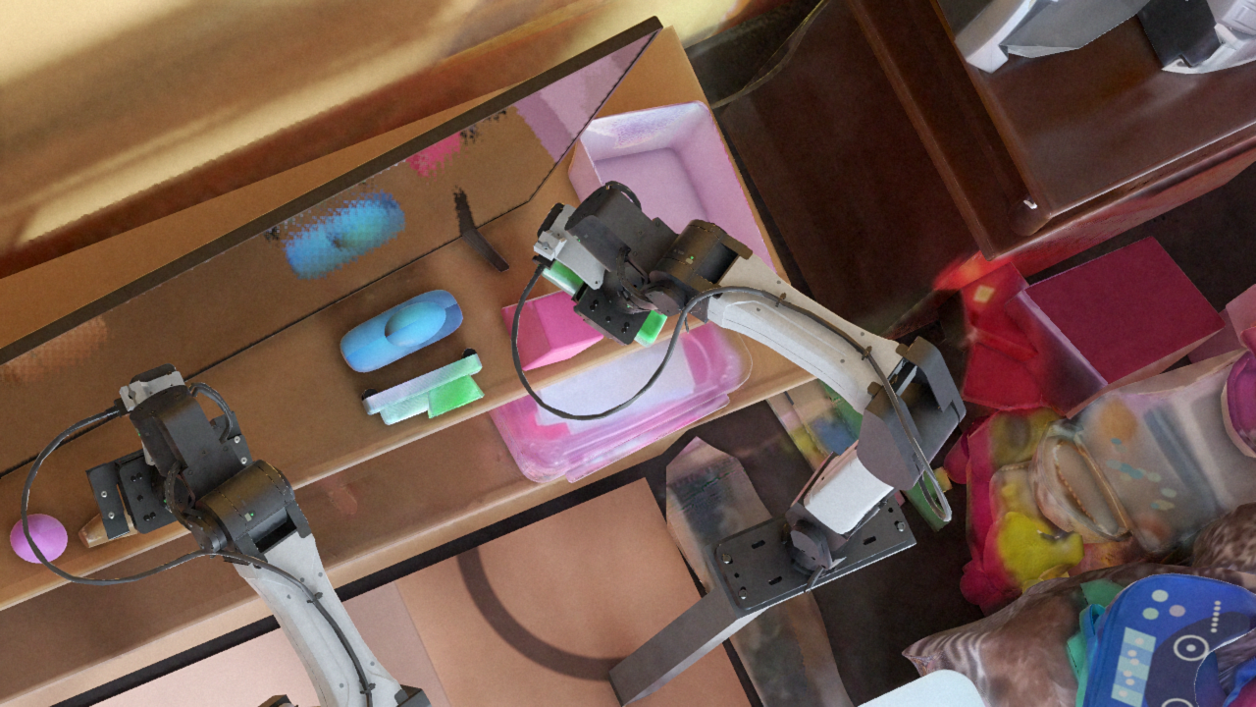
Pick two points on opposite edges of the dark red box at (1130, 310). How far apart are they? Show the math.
Actual span ≈ 21.4 cm
Endpoints: (1024, 363), (1191, 281)
Span in pixels = sqrt((1191 - 1024)^2 + (363 - 281)^2) = 186 px
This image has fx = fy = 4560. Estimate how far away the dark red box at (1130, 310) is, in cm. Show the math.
Depth = focal length * actual span / span in pixels = 4560 * 21.4 / 186 = 524.6 cm
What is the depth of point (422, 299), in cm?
451.6
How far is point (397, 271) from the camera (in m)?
4.55
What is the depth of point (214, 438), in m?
3.90
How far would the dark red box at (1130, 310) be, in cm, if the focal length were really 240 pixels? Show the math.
Depth = focal length * actual span / span in pixels = 240 * 21.4 / 186 = 27.6 cm
